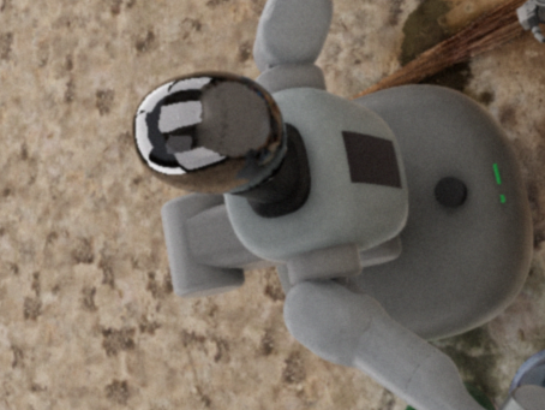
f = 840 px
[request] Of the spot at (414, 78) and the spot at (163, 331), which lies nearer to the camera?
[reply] The spot at (414, 78)
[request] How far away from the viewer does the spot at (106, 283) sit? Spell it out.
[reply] Two hundred forty-two centimetres
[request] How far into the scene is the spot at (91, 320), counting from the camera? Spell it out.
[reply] Two hundred forty-three centimetres
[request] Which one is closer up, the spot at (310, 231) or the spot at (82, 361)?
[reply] The spot at (310, 231)
